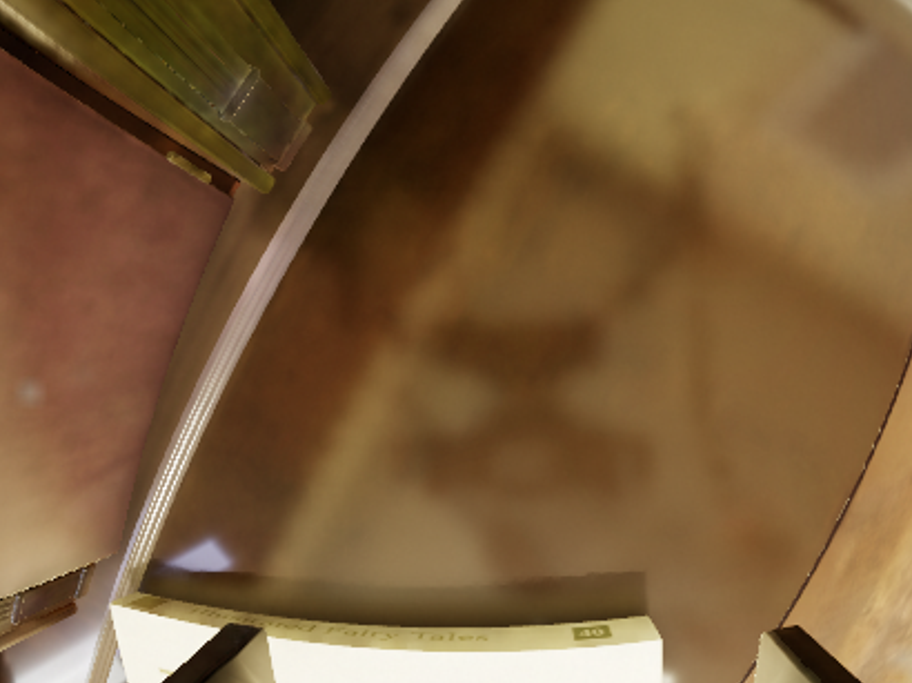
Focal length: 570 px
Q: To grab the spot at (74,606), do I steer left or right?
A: left
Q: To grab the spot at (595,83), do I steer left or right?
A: right
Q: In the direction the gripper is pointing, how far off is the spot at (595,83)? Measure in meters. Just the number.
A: 0.087
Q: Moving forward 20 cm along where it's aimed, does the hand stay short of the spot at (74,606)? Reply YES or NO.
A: NO
